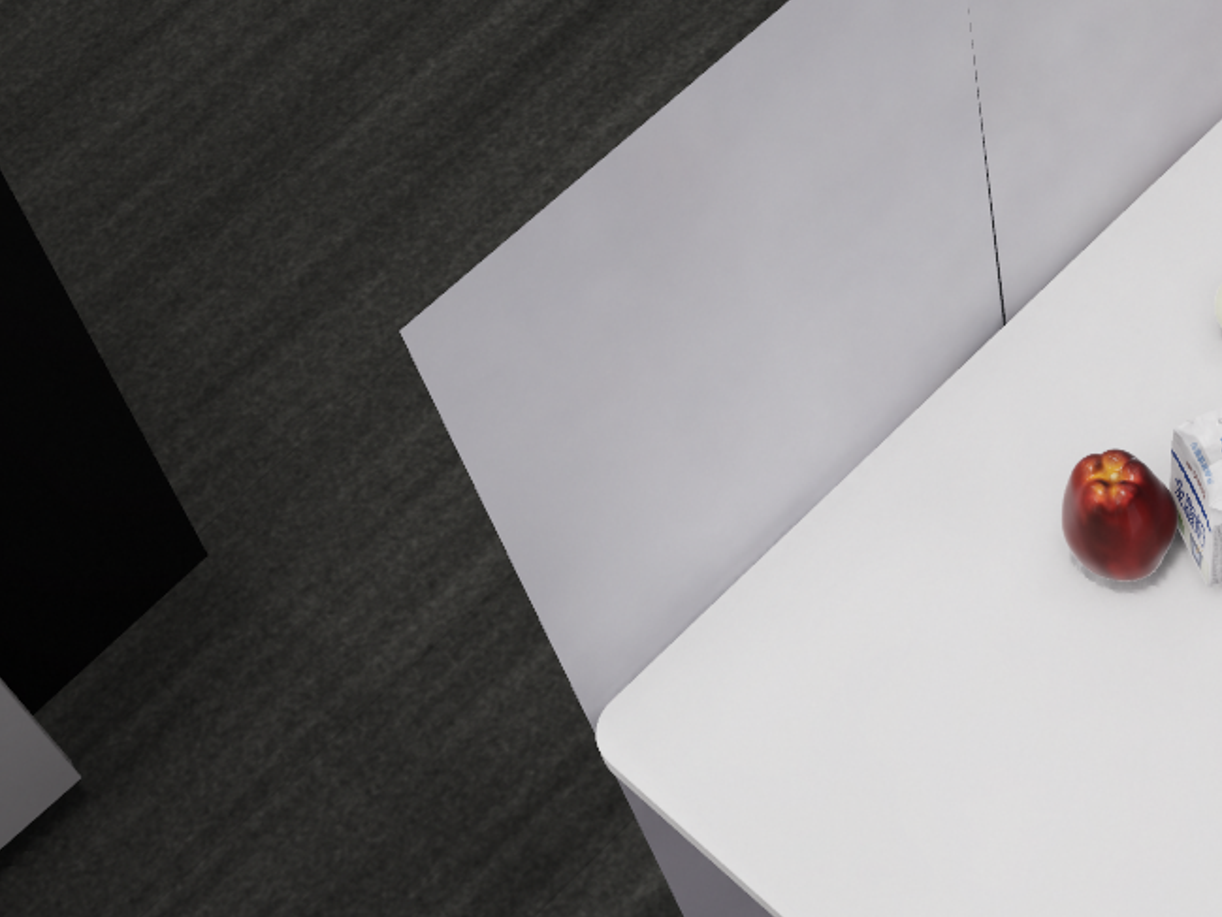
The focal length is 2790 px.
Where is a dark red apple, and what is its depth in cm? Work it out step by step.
Position in the image: (1130, 522)
Edges: (1065, 489), (1171, 542)
Apparent span = √((1171 - 1065)² + (542 - 489)²) = 119 px
True span ≈ 7.6 cm
Distance = focal length · true span / apparent span = 2790 · 7.6 / 119 = 178.2 cm
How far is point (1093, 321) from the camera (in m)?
1.898
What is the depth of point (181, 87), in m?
3.066
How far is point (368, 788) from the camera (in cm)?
259.2
